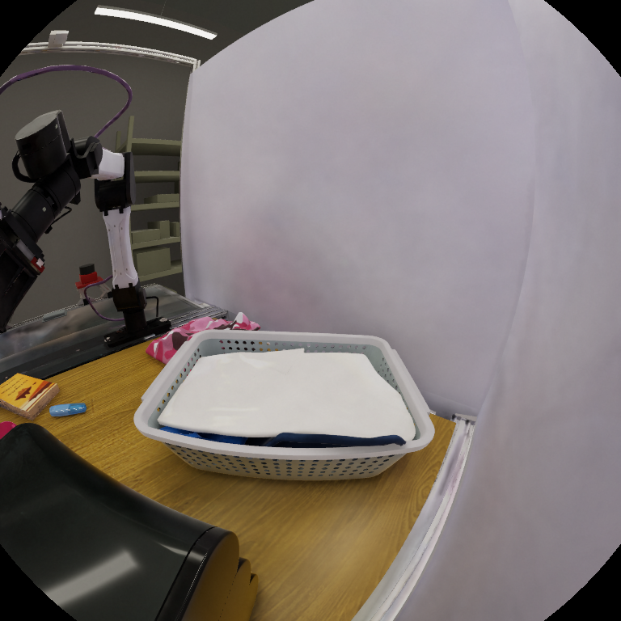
The white basket at x=396, y=369 or pixel x=386, y=283, which one's closer? Answer in JSON.

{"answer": "white basket at x=396, y=369"}

In terms of distance from the camera, does pixel x=511, y=493 exceed the white cloth at x=306, y=385? Answer in JSON.

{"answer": false}

Has the orange book at x=19, y=391 got more than 20 cm of space between it and the camera? Answer in JSON.

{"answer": true}

So which is further, pixel x=348, y=595 or pixel x=249, y=553? Answer in JSON.

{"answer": "pixel x=249, y=553"}

